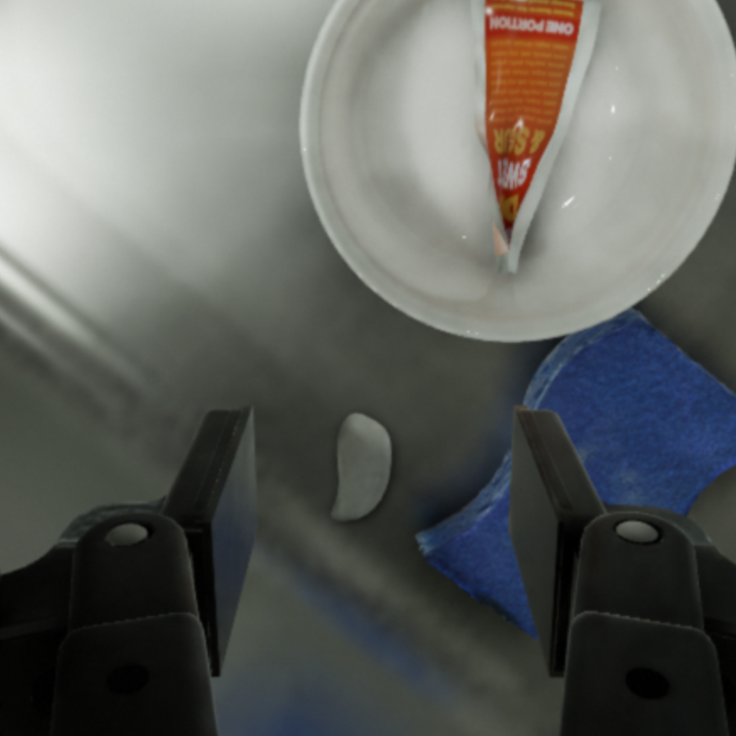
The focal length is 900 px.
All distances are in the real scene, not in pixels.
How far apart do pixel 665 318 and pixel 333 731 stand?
0.172 meters

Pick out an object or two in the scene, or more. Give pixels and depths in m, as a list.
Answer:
- red orange sauce packet [547,61]: 0.265 m

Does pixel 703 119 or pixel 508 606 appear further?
pixel 508 606

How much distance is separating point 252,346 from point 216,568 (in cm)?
19.9

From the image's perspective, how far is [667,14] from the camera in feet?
0.783

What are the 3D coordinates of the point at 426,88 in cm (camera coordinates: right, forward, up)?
(1.8, 27.5, 8.7)

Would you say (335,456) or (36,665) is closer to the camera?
(36,665)

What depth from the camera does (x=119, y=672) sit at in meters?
0.072

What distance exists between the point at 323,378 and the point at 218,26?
120 mm

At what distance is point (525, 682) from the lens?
0.350m

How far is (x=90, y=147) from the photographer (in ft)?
0.939

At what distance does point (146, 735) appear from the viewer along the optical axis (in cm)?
6.6

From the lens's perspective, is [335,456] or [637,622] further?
[335,456]

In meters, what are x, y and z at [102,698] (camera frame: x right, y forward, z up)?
(-0.020, 0.069, -0.025)

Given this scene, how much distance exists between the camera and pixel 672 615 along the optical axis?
0.085 m

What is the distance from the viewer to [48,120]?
283 mm

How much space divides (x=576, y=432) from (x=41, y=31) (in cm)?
21.3

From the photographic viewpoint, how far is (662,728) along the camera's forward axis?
6.6 centimetres
